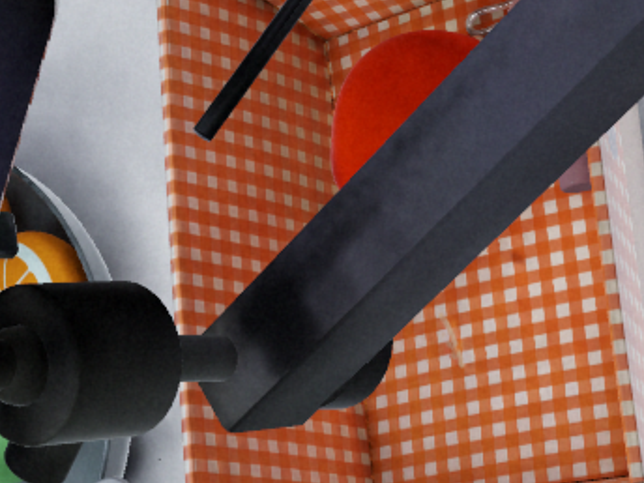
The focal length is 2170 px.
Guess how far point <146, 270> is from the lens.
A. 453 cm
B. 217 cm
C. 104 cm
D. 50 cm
C
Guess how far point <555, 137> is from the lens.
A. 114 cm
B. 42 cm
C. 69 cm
B
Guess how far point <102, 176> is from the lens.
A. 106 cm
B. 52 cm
A
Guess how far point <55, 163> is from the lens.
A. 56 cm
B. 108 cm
B
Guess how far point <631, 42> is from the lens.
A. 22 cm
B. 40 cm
B
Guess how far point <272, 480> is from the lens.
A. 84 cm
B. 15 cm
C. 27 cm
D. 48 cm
A
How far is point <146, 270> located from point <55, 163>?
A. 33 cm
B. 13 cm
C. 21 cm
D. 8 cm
D
